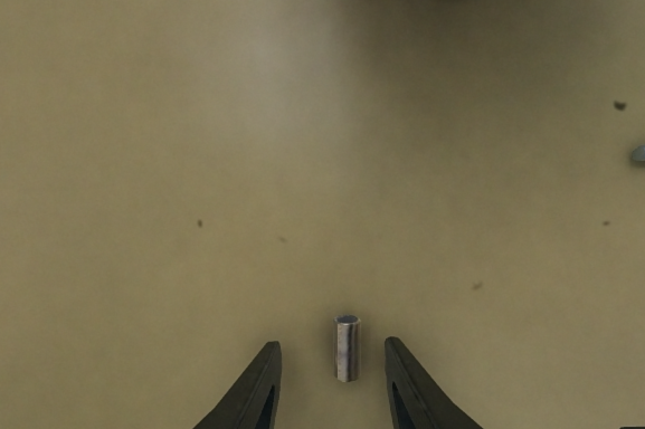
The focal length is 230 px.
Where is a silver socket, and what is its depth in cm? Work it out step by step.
Position in the image: (341, 334)
Endpoints: (333, 348), (360, 348)
Span in pixels = 360 - 333 = 27 px
Real span ≈ 1.2 cm
Distance from the camera = focal length × real span / span in pixels = 230 × 1.2 / 27 = 10.2 cm
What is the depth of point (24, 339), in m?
0.12
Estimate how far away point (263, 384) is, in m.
0.07
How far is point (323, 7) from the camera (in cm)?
11.0
